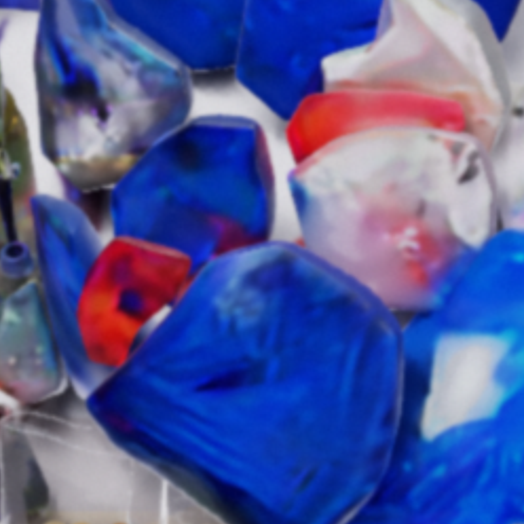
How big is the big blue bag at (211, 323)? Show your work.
Real size ~ 31.3 cm
Edge pixels: (115, 186), (350, 519)
Size in pixels = sqrt((350 - 115)**2 + (519 - 186)**2) = 408 px
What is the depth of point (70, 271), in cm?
97.6
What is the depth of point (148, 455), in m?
0.903
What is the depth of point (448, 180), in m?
1.159
